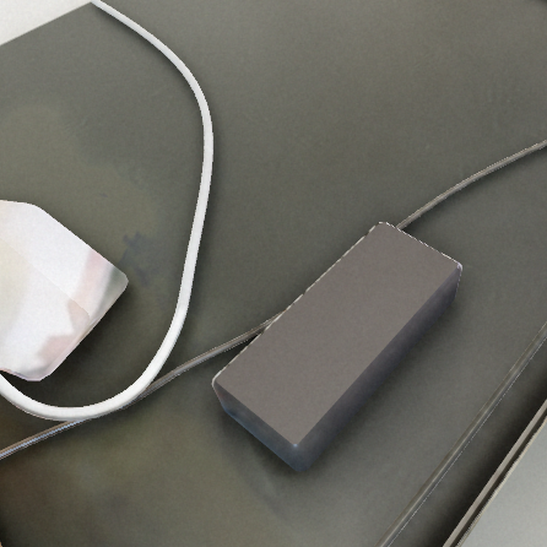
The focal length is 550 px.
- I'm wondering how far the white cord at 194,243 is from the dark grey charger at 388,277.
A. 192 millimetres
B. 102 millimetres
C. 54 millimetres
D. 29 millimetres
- B
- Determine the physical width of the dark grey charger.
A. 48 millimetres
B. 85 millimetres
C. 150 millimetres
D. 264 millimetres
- A
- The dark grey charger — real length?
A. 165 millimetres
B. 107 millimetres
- B
